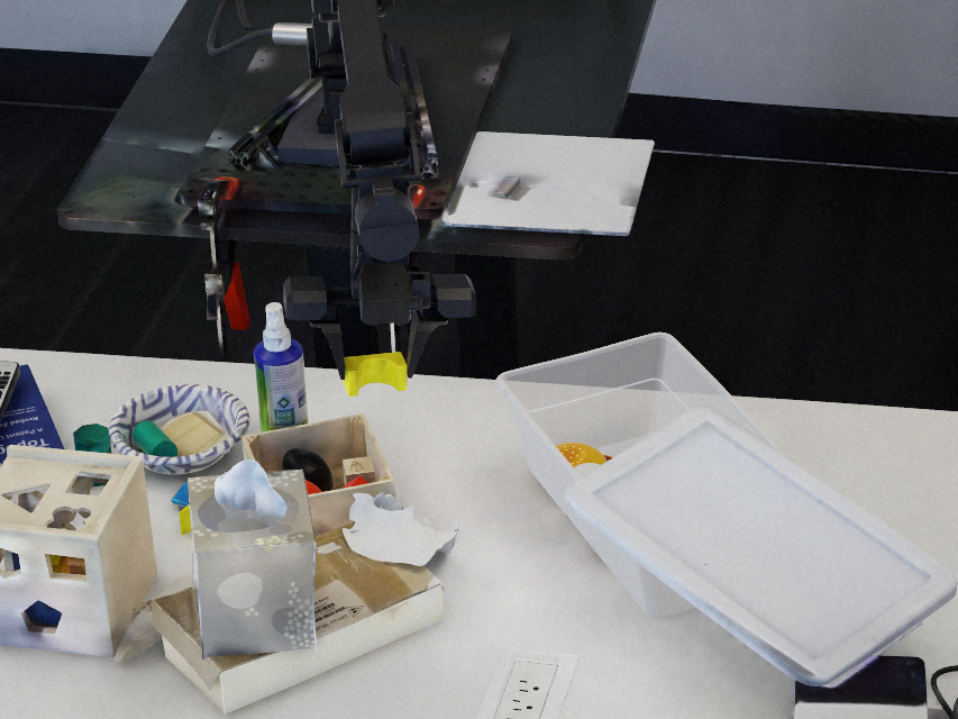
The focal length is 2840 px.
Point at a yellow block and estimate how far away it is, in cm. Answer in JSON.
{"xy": [371, 366], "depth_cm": 284.6}
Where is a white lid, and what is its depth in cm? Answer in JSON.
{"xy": [698, 516], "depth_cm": 268.3}
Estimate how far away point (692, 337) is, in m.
4.593
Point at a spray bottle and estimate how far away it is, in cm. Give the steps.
Position in the image: (275, 370)
Edges: (257, 386), (305, 382)
Apparent size = √((305 - 257)² + (386 - 382)²) = 48 px
Real size ≈ 5.0 cm
Depth = focal length × real size / apparent size = 2840 × 5.0 / 48 = 295.8 cm
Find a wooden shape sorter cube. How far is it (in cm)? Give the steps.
Position in the image: (18, 509)
Edges: (49, 650), (68, 449)
Apparent size = √((68 - 49)² + (650 - 449)²) = 202 px
Real size ≈ 19.8 cm
Depth = focal length × real size / apparent size = 2840 × 19.8 / 202 = 278.4 cm
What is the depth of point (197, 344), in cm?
466.9
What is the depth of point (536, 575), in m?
2.817
